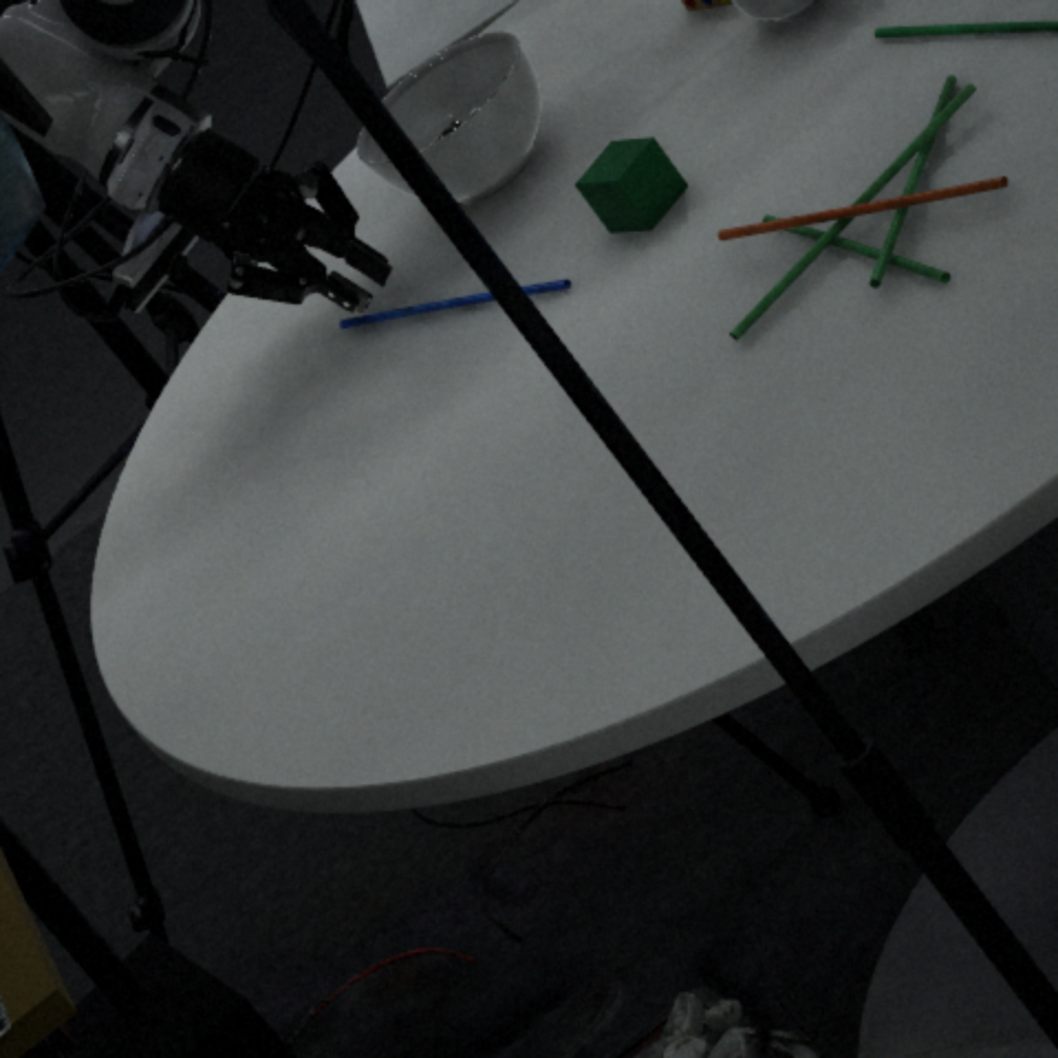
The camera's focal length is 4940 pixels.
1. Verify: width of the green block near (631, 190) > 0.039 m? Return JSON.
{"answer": true}
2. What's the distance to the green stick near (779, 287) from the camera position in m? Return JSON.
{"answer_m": 3.39}
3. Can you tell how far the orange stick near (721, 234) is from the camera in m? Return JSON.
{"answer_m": 3.47}
